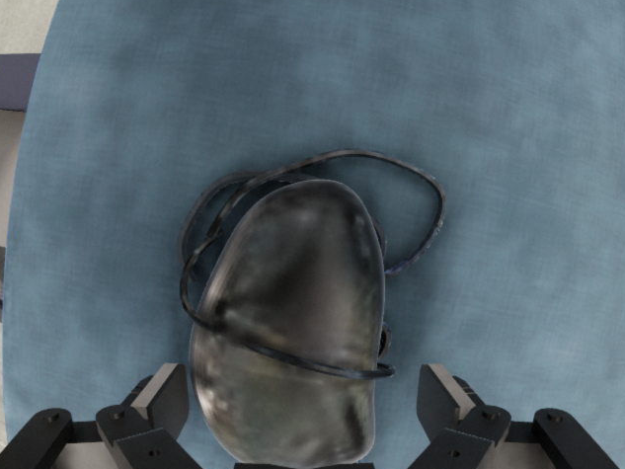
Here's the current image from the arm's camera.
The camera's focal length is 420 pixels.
What is the distance between the camera and the computer mouse at pixel <281, 297>?
=> The camera is 12.1 centimetres from the computer mouse at pixel <281, 297>.
How far away does point <456, 33> sit from the point where this was shot?
=> Around 15.2 centimetres.
Say whether point <7, 384> is located less than 30 centimetres from the camera that shot this. (yes/no)
=> Yes.
I wonder if point <262, 382> is further away from the camera than point <443, 265>. (yes/no)
=> No.
Give me the range from the camera to point <454, 317>.
=> It's 16.1 centimetres away.
How far does the camera sit from point <93, 289>?
=> I'd say 15.4 centimetres.
